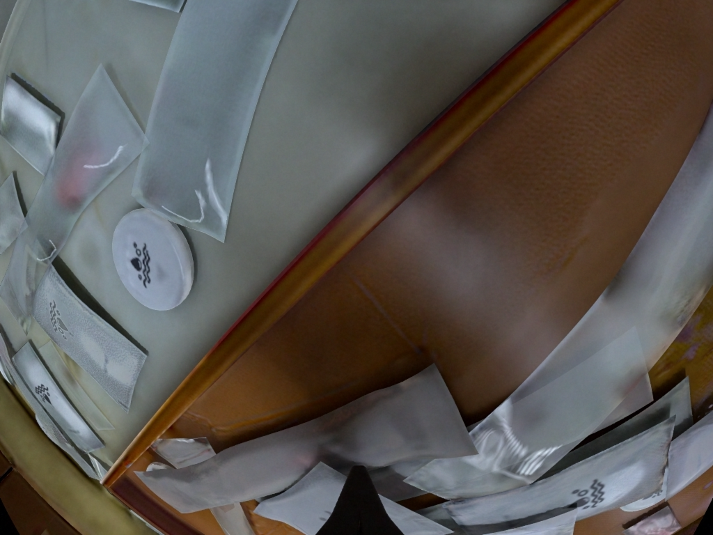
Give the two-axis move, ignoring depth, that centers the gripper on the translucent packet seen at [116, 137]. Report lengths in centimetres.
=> left by 9.4; up by 12.3
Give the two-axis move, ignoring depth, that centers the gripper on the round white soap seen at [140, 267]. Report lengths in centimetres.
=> left by 8.6; up by 7.1
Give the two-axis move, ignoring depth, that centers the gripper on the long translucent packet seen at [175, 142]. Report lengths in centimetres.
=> left by 6.3; up by 11.6
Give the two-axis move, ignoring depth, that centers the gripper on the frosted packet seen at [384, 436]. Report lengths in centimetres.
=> right by 1.0; up by 1.0
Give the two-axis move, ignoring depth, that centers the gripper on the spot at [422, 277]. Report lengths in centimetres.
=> right by 1.9; up by 7.2
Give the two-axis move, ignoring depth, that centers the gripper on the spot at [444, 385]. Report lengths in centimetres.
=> right by 2.9; up by 3.4
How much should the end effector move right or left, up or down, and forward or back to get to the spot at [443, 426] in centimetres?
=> right by 3.1; up by 1.7; forward by 0.8
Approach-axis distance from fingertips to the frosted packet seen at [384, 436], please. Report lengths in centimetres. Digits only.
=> 1.1
